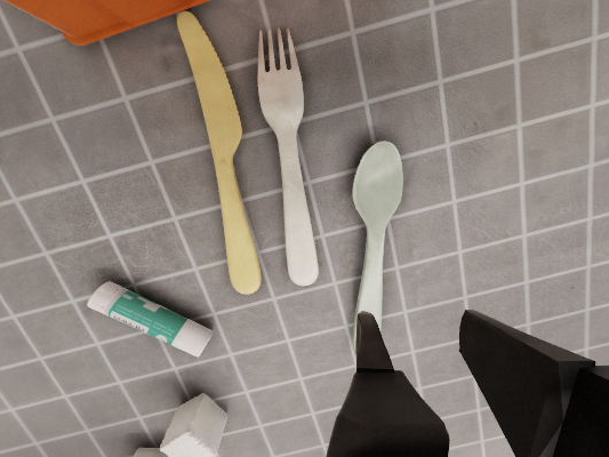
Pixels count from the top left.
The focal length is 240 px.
Which is more close to camera, the green spoon at [371, 195] or the white fork at [289, 96]? Answer in a sentence. -> That's the white fork.
For the yellow knife at [222, 126] and the white cube at [199, 430], whose distance to the camera is larger? Answer in a sentence. -> The white cube is farther.
Could you estimate how far the surface at [430, 210] is from the camera? Answer in a sentence. -> It's roughly 16.9 cm from the lens.
Determine whether the surface at [563, 23] is positioned at a distance of less than 8 cm from the camera. Write 1 for yes and 0 for no. -> 0
Distance from the white fork at [289, 96] to the white cube at [199, 430]? Answer in a sentence. -> They're about 23.6 cm apart.
If I'm looking through this camera, how far away is the surface at [302, 296]? Tell me briefly. -> About 18.6 cm from the camera.
Tell me how far into the scene the surface at [211, 418] sits, measured from the camera. Answer in a sentence. -> It's roughly 19.5 cm from the lens.
The green spoon at [371, 195] from the yellow knife at [222, 126], distance? Tell me briefly. -> Best guess: 10.5 cm.
